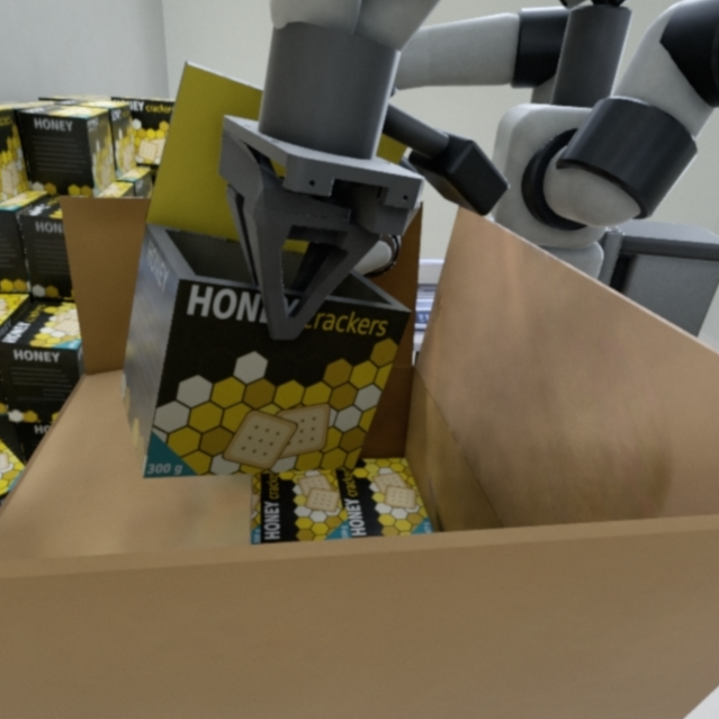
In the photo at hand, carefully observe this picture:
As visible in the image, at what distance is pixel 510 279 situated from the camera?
0.45 metres

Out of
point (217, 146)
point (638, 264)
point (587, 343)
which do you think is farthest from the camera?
point (638, 264)

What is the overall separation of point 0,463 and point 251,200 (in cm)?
59.8

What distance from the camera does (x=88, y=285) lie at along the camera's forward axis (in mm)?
572

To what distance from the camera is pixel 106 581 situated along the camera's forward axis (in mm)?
126

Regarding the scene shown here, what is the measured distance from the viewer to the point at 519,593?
15.6 centimetres

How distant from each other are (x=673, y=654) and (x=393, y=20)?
26.6 centimetres

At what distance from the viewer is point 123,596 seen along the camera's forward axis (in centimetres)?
13.1

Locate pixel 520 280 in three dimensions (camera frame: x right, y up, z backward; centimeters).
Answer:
(12.7, 6.2, -43.8)

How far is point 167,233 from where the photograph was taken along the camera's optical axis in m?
0.34

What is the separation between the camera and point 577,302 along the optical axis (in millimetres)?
362

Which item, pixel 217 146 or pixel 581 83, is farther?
pixel 581 83

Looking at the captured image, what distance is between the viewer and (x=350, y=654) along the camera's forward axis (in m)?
0.16

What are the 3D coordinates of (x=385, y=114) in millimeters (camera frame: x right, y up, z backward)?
(12, 113, -254)

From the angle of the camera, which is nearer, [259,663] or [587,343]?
[259,663]

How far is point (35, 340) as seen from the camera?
71.3 centimetres

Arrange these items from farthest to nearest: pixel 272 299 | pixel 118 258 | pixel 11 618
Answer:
pixel 118 258 → pixel 272 299 → pixel 11 618

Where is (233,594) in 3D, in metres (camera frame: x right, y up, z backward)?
(-0.033, -0.061, -0.137)

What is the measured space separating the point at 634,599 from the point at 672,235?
570mm

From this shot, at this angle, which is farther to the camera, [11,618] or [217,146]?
[217,146]

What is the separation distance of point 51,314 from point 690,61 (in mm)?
806

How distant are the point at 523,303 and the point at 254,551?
1.136ft

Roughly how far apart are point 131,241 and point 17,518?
11.74 inches
